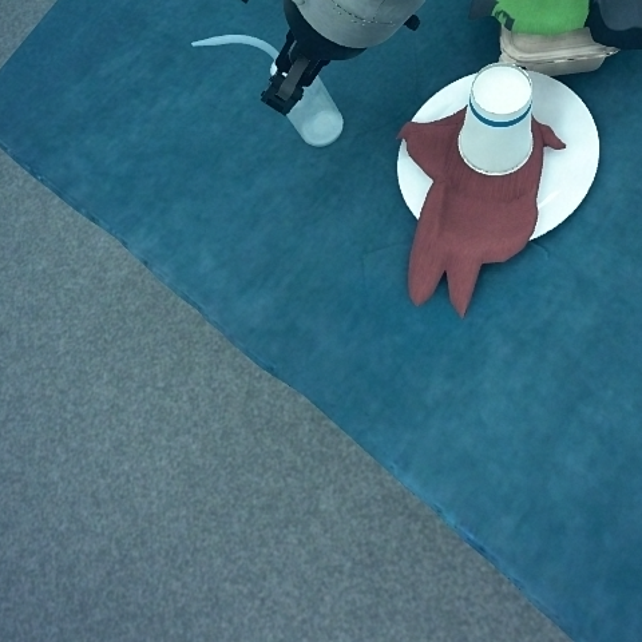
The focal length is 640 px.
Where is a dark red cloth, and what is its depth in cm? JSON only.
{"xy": [462, 224], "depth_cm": 61.8}
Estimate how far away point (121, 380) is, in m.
1.554
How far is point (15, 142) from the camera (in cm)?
82.1
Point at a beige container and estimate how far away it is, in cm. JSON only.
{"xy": [546, 68], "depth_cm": 64.3}
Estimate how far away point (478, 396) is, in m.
0.586
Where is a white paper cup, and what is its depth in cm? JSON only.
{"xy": [486, 141], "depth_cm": 56.3}
